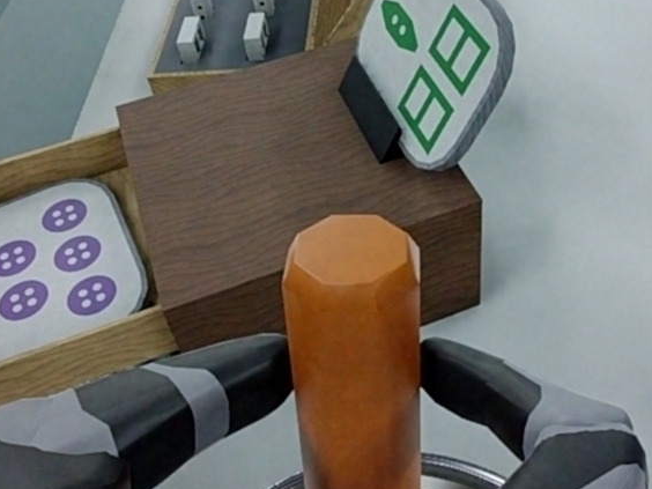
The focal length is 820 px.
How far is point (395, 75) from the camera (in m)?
0.411
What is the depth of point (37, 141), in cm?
186.0
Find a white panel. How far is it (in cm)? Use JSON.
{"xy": [438, 37], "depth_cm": 38.5}
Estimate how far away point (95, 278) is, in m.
0.404
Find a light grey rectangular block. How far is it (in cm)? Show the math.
Location: (186, 45)
Edges: (190, 17), (190, 63)
Size in the image = 63 - 17 = 46 px
Real size ≈ 3.5 cm
Distance = focal length · real size / size in the image = 820 · 3.5 / 46 = 62.4 cm
